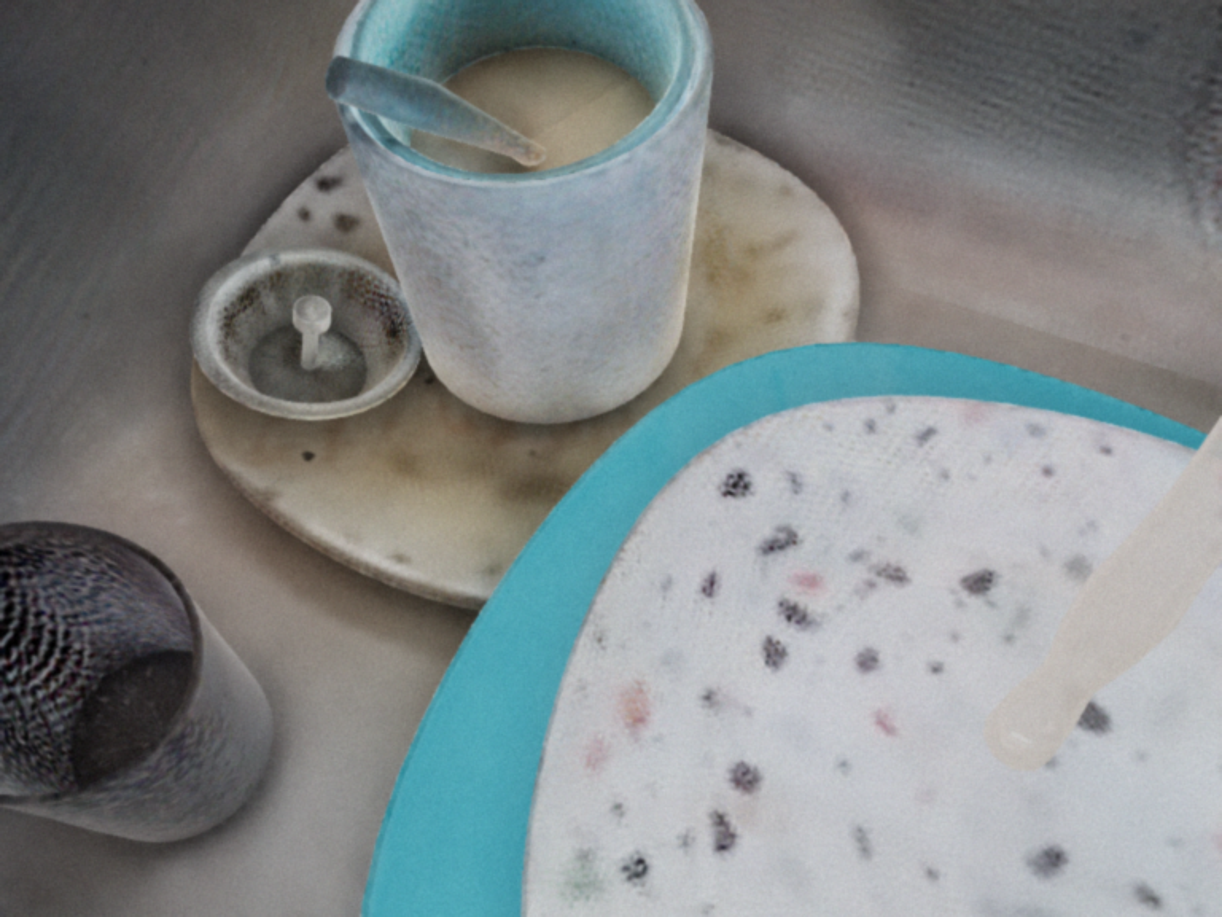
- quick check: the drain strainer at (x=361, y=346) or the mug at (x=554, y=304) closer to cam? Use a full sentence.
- Of the two, the drain strainer at (x=361, y=346) and the mug at (x=554, y=304), the one nearest the camera is the mug.
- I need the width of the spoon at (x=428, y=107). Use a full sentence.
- In reality, the spoon at (x=428, y=107) is 1.0 centimeters wide.
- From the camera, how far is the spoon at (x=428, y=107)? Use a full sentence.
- The camera sees the spoon at (x=428, y=107) at a depth of 20.9 centimeters.
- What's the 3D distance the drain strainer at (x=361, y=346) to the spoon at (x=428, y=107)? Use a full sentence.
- In the real scene, the drain strainer at (x=361, y=346) and the spoon at (x=428, y=107) are separated by 10.3 centimeters, point to point.
